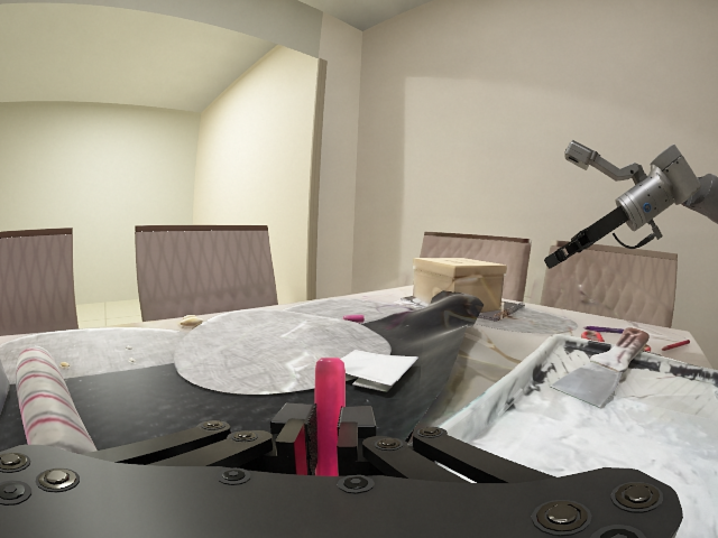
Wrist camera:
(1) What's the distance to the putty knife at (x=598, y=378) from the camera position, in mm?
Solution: Approximately 277 mm.
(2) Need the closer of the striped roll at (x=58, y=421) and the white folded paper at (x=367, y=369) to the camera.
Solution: The striped roll.
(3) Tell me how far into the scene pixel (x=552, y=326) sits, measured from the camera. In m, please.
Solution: Approximately 0.625 m.
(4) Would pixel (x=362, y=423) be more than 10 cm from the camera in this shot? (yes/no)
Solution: No.
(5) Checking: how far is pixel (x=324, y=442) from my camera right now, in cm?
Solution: Approximately 8.1 cm.
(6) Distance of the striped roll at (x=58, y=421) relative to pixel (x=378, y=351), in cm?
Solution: Approximately 41.4 cm.
